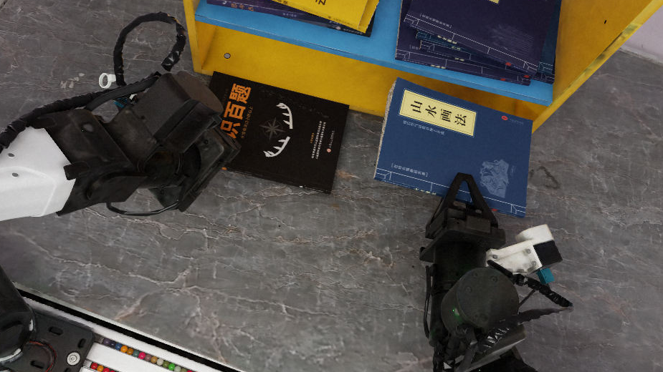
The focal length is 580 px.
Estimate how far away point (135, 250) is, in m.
0.755
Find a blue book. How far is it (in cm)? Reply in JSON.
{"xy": [500, 152], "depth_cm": 70.4}
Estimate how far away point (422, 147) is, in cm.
68.6
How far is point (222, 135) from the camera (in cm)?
66.9
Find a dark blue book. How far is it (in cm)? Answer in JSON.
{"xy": [458, 12], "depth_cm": 76.8}
